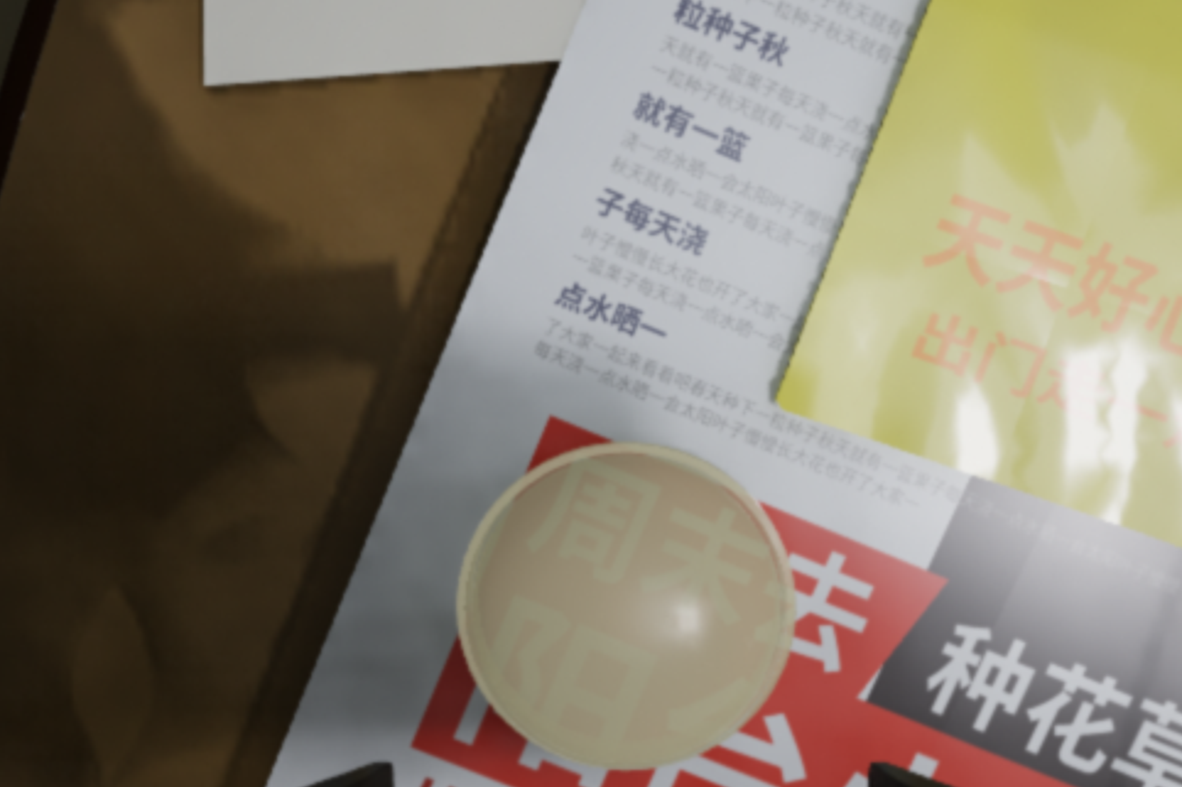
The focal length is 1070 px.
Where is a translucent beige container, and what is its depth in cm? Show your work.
Location: (653, 646)
Edge pixels: (456, 605), (796, 605)
Span in the image = 796 - 456 = 340 px
Real span ≈ 5.7 cm
Depth = focal length · real span / span in the image = 1070 · 5.7 / 340 = 17.9 cm
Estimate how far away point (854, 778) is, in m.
0.19
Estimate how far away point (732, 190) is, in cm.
17.9
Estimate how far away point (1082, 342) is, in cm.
18.1
